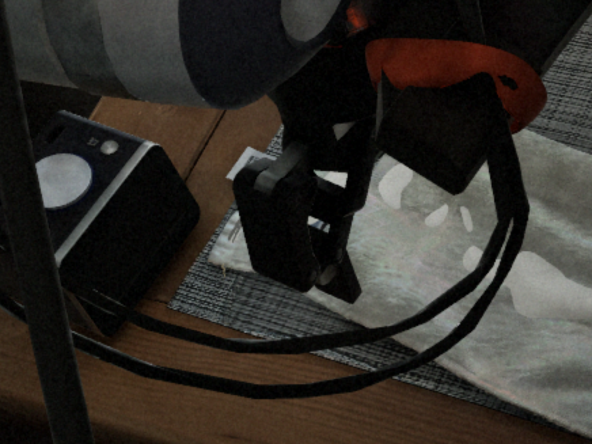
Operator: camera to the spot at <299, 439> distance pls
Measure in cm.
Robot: roughly 91.0 cm
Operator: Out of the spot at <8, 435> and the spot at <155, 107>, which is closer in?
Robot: the spot at <155, 107>
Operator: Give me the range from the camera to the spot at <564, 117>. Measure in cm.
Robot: roughly 101.2 cm
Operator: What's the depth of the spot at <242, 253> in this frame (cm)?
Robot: roughly 98.7 cm
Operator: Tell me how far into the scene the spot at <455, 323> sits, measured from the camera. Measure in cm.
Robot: roughly 92.3 cm
